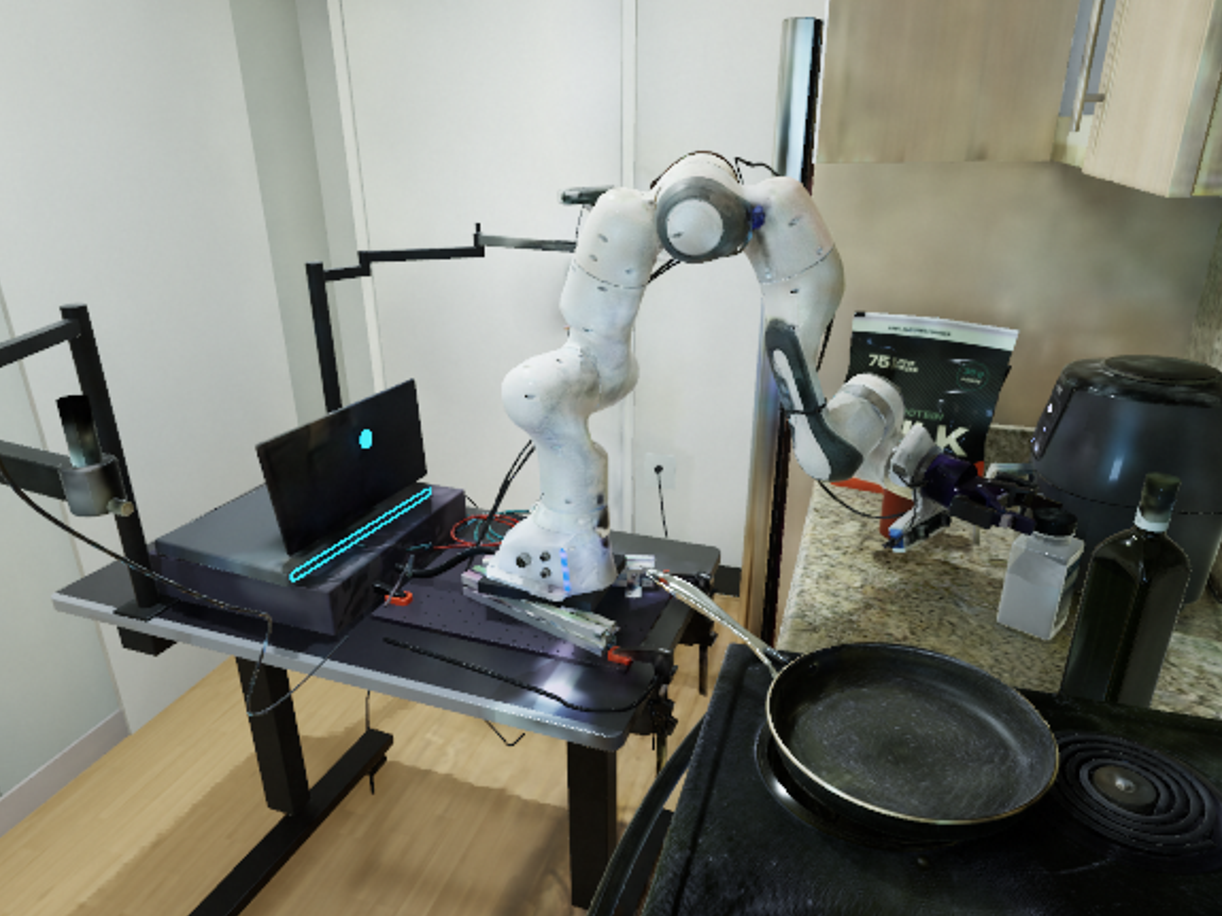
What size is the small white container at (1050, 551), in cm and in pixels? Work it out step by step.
Real size: about 17.6 cm
Edge pixels: (1027, 632), (1056, 508)
Size in the image = sqrt((1056 - 1027)^2 + (632 - 508)^2) = 127 px
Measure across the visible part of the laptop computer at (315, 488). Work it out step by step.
Real size: about 45.5 cm
Edge pixels: (198, 563), (420, 421)
Size in the image = sqrt((420 - 198)^2 + (563 - 421)^2) = 264 px
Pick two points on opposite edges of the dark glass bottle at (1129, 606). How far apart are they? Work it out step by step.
Real size: about 23.6 cm
Edge pixels: (1106, 700), (1157, 497)
Size in the image = sqrt((1157 - 1106)^2 + (700 - 497)^2) = 209 px
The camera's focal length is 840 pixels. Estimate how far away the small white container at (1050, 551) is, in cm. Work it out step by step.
Distance from the camera = focal length * real size / size in the image = 840 * 17.6 / 127 = 116.4 cm
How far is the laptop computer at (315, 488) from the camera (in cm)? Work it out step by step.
Distance from the camera = focal length * real size / size in the image = 840 * 45.5 / 264 = 144.8 cm
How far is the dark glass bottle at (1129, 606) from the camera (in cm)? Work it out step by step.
Distance from the camera = focal length * real size / size in the image = 840 * 23.6 / 209 = 94.9 cm
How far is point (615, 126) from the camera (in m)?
2.548
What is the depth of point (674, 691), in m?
2.541
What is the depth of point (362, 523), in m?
1.502
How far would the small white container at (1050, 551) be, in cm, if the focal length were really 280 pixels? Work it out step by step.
Distance from the camera = focal length * real size / size in the image = 280 * 17.6 / 127 = 38.8 cm
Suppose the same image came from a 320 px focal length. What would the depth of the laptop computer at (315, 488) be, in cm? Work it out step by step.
Distance from the camera = focal length * real size / size in the image = 320 * 45.5 / 264 = 55.2 cm
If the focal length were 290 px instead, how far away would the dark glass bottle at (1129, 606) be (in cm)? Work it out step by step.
Distance from the camera = focal length * real size / size in the image = 290 * 23.6 / 209 = 32.7 cm
